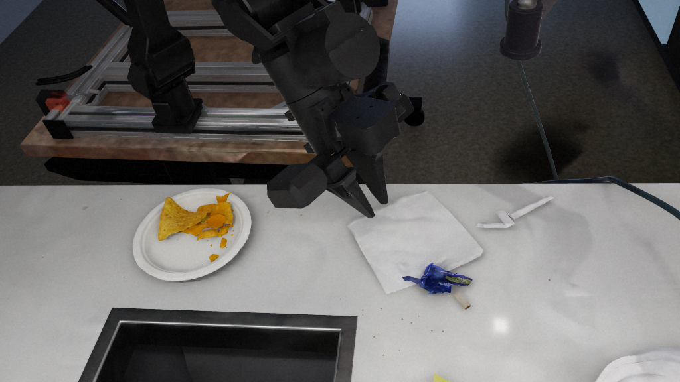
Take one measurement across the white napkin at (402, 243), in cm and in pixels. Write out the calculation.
Physical size ≈ 12.2 cm
Edge pixels: (367, 260), (456, 219)
Apparent size = √((456 - 367)² + (260 - 219)²) = 98 px
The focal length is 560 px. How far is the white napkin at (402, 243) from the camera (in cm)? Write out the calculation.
Depth = focal length · physical size / apparent size = 560 · 12.2 / 98 = 69.7 cm
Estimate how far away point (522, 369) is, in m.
0.55
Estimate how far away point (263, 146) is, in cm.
90.2
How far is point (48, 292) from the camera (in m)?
0.68
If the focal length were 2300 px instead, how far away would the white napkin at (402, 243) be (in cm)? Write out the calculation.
Depth = focal length · physical size / apparent size = 2300 · 12.2 / 98 = 286.3 cm
